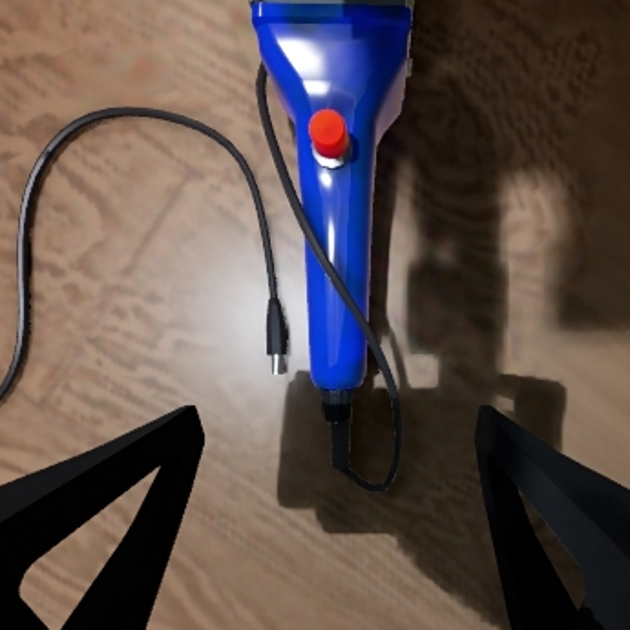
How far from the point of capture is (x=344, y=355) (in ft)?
0.50

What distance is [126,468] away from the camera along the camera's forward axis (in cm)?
9.2

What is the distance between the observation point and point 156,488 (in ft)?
0.36

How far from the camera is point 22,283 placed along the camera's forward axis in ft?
0.71

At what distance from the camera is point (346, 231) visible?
0.15 m

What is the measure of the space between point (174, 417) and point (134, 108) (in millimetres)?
157

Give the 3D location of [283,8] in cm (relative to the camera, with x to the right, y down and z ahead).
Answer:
(-0.5, -9.0, 13.9)

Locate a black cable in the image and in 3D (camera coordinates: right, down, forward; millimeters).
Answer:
(278, 340), at (-12, 16, 192)

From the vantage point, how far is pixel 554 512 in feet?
0.20

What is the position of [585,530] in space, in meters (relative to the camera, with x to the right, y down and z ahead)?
(0.043, 0.034, 0.052)

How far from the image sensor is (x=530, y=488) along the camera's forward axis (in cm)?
7.1

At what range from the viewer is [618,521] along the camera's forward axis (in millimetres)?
49
